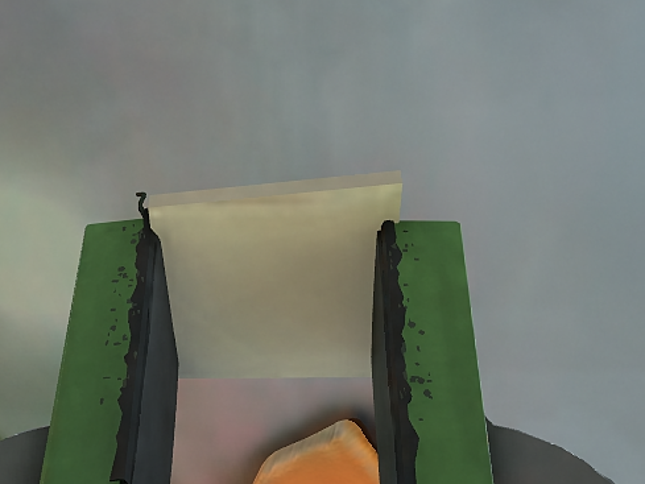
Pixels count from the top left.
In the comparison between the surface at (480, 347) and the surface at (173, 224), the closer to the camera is the surface at (173, 224).
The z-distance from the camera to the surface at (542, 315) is twenty-four centimetres.
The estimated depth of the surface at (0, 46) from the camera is nineteen centimetres.
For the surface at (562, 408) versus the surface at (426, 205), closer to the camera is the surface at (426, 205).
